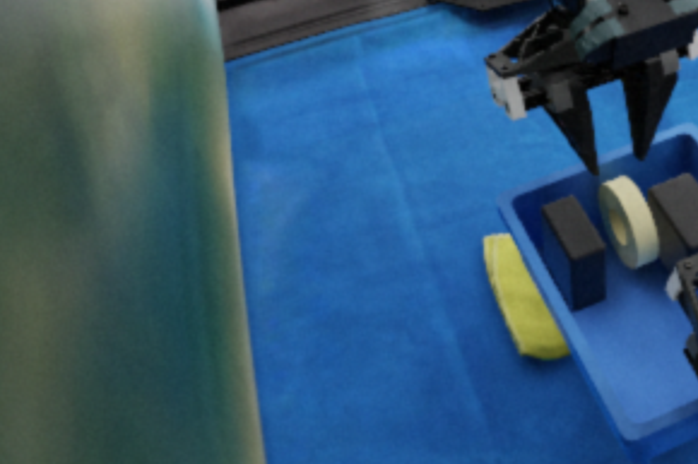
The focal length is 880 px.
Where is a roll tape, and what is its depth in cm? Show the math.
Pixel: (631, 232)
Edge pixels: (613, 180), (644, 264)
Span in the image = √((644 − 613)² + (264 − 180)²) = 90 px
Physical span ≈ 6.9 cm
Distance = focal length × physical span ÷ span in the image = 880 × 6.9 ÷ 90 = 67.5 cm
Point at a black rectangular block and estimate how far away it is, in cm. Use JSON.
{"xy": [566, 224], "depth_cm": 64.8}
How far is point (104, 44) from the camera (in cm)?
65.4
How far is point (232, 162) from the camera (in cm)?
96.9
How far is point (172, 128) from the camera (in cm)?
81.1
